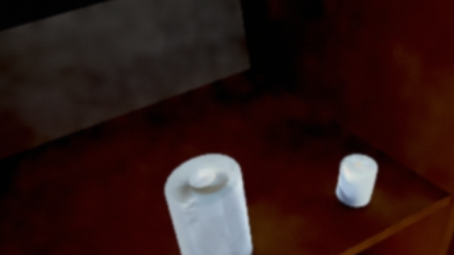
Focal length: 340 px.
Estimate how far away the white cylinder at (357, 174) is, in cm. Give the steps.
Actual size ≈ 9.2 cm
Edge pixels: (353, 206), (360, 155)
Size in pixels = sqrt((360 - 353)^2 + (206 - 155)^2) = 51 px
Depth = focal length * actual size / size in pixels = 340 * 9.2 / 51 = 61.3 cm
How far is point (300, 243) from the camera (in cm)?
56.4
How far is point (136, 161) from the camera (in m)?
0.85
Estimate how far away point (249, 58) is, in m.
1.14
